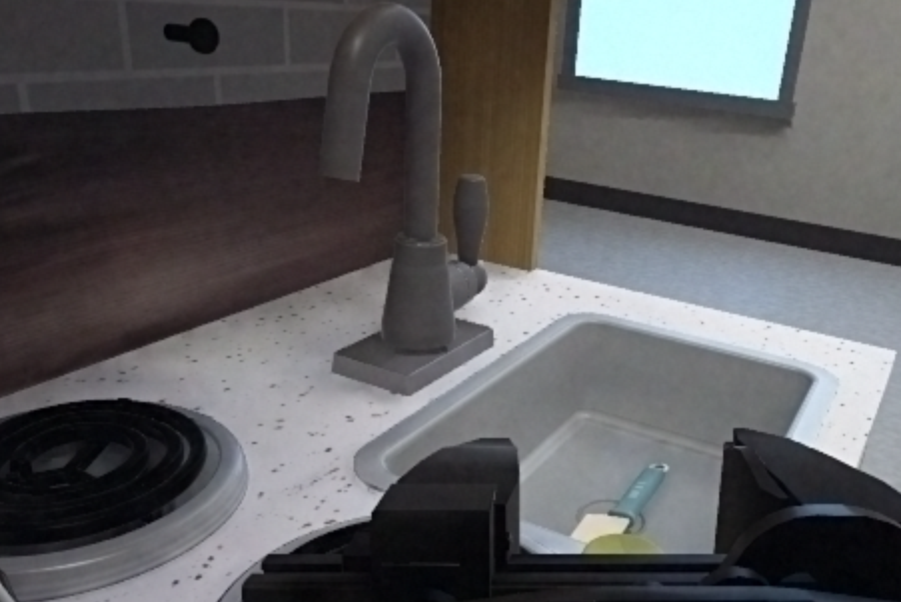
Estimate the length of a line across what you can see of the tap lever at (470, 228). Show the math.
True size ≈ 5.6 cm
Edge pixels: (470, 174), (470, 266)
Size in pixels = 266 - 174 = 92 px
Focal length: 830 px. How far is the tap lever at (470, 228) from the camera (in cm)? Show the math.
Depth = focal length × true size / size in pixels = 830 × 5.6 / 92 = 50.5 cm
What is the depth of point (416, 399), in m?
0.444
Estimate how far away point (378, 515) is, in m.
0.099
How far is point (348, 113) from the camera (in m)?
0.369
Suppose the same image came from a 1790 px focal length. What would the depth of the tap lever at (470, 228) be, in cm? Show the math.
Depth = focal length × true size / size in pixels = 1790 × 5.6 / 92 = 109.0 cm
